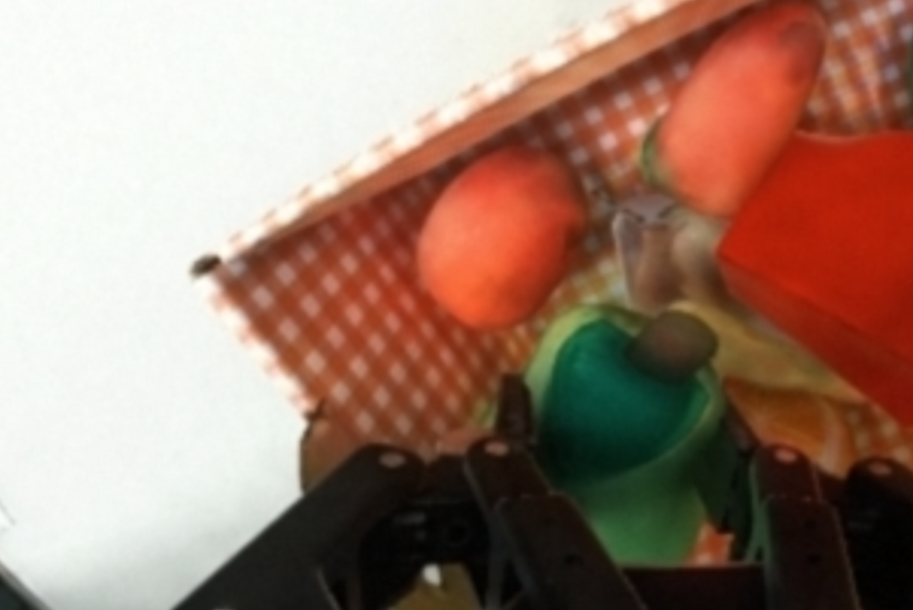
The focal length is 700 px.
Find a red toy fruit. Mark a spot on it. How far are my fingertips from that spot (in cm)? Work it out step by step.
Where the fingertips would meet: pixel (605, 408), depth ≈ 17.2 cm
Red toy fruit: pixel (480, 250), depth ≈ 18.7 cm
Forward = object depth - fingertip depth = 18.7 - 17.2 = 1.5 cm
Right of the fingertips ≈ -3.1 cm
Down from the fingertips ≈ -4.1 cm
Distance = √(forward² + right² + down²) = √(1.5² + (-3.1)² + (-4.1)²) = 5.4 cm
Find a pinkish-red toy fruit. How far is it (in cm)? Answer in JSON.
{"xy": [750, 113], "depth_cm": 16.2}
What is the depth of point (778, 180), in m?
0.176
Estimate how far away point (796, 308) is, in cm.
16.2
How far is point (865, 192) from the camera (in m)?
0.165
